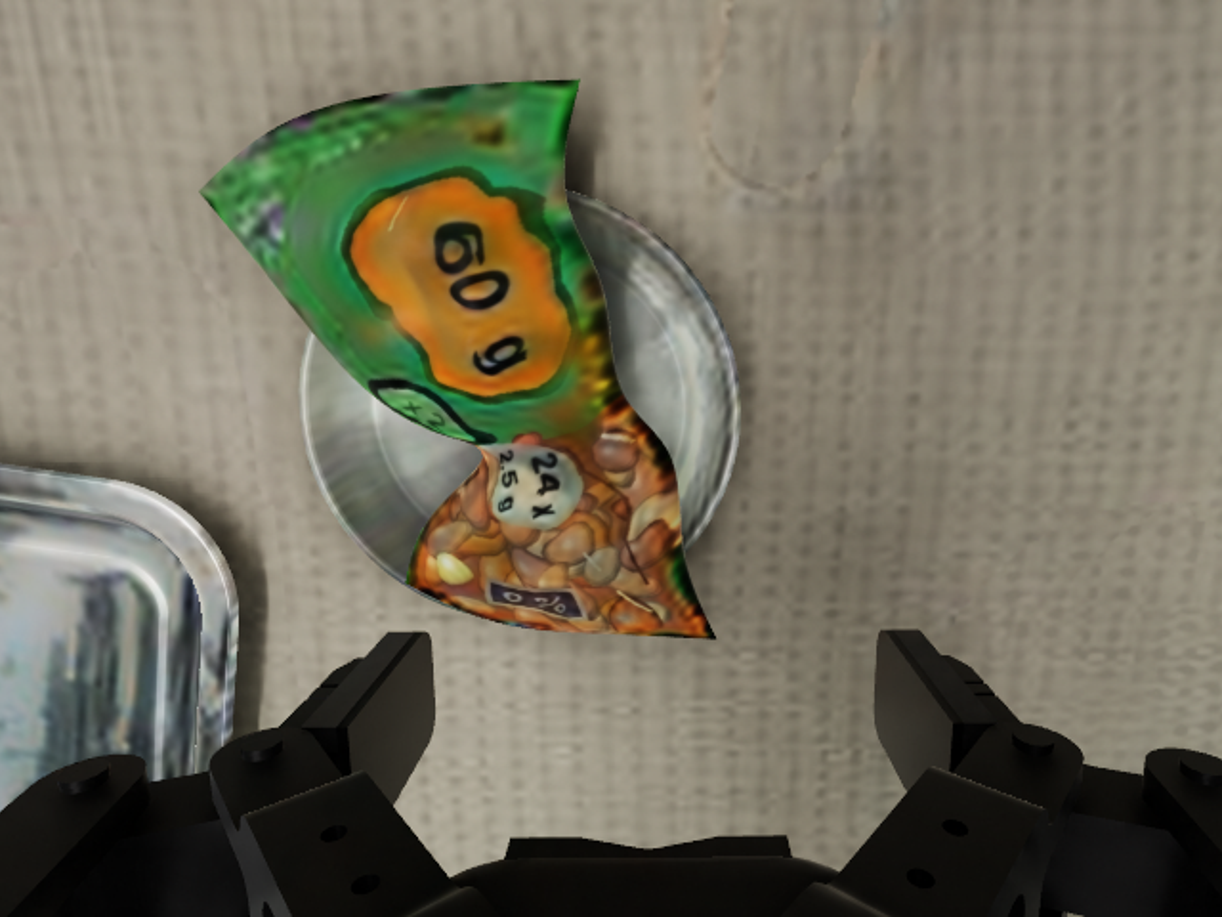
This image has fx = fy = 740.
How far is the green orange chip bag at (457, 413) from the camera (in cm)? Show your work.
True size ≈ 16.0 cm
Endpoints: (379, 95), (509, 624)
Apparent size = √((509 - 379)² + (624 - 95)²) = 545 px
Distance = focal length · true size / apparent size = 740 · 16.0 / 545 = 21.7 cm
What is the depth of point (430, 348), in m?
0.205
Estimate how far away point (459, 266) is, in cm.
19.8
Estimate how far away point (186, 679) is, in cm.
27.2
